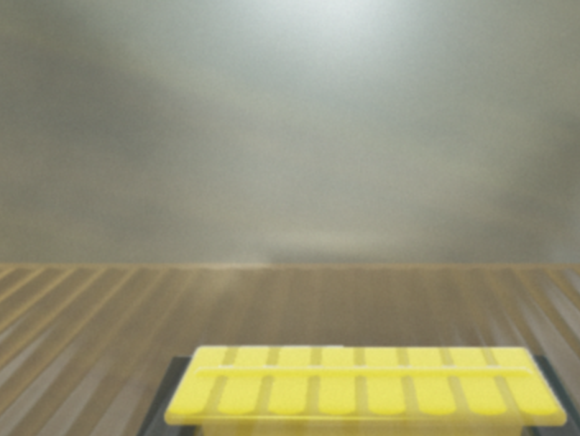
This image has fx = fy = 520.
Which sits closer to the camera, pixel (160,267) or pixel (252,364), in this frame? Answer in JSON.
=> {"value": "pixel (252,364)"}
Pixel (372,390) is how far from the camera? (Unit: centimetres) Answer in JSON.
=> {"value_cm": 6.9}
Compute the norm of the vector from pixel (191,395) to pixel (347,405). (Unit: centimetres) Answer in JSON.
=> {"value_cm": 2.1}
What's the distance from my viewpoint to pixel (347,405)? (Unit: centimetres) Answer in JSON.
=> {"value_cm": 6.6}
